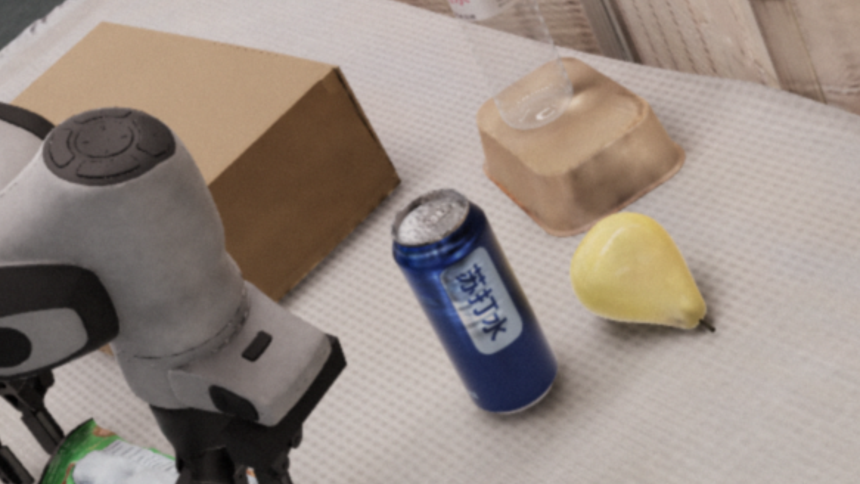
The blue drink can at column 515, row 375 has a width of 0.06 m.
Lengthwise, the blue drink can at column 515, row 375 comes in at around 0.16 m.
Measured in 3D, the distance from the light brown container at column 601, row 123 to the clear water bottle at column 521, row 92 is 0.06 m.
